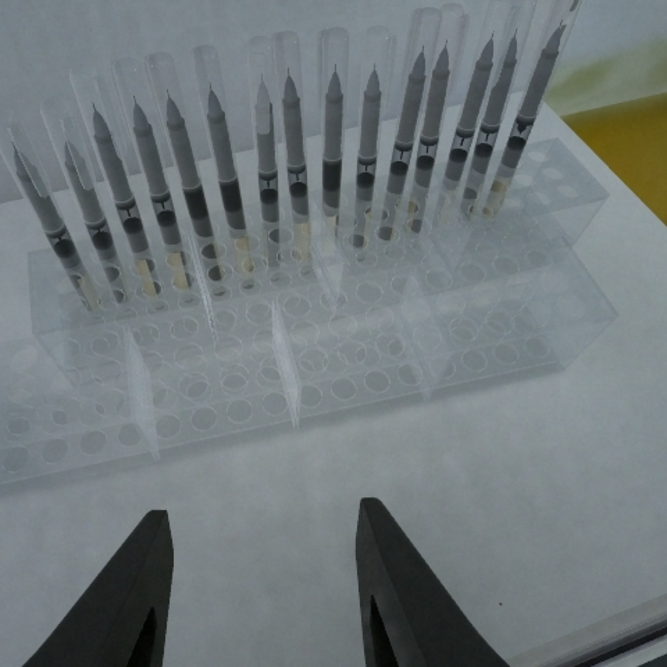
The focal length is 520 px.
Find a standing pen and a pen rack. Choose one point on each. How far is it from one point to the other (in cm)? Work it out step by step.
Standing pen: at (335, 39), depth ≈ 20.2 cm
Pen rack: at (480, 357), depth ≈ 28.5 cm
Offset in the image plane ≈ 15.6 cm
Depth offset = 28.5 - 20.2 = 8.3 cm
Distance = sqrt(offset in the image plane^2 + depth offset^2) = sqrt(15.6^2 + 8.3^2) = 17.7 cm
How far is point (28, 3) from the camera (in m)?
0.262
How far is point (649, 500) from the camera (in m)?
0.247
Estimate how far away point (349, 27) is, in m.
0.328
